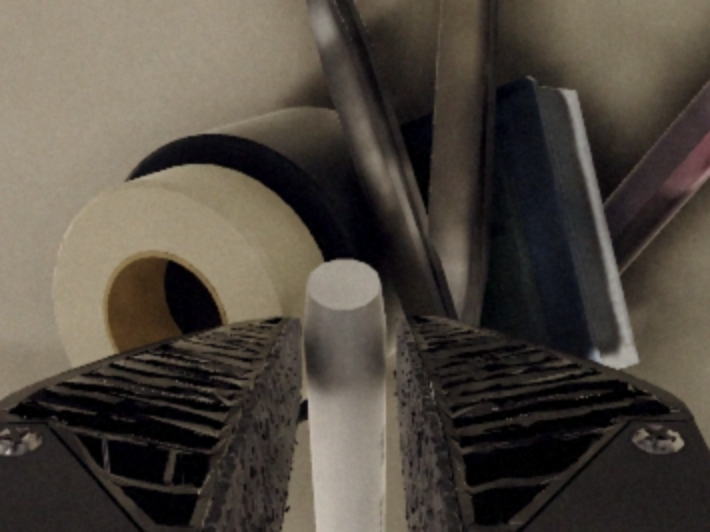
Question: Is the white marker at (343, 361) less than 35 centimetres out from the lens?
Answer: yes

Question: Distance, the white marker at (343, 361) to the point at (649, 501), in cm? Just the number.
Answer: 6.2

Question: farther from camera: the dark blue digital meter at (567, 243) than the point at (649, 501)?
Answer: yes

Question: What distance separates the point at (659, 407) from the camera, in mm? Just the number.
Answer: 114

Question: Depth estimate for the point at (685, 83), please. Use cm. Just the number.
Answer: 18.6

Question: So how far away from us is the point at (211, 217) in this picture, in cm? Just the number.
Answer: 17.2

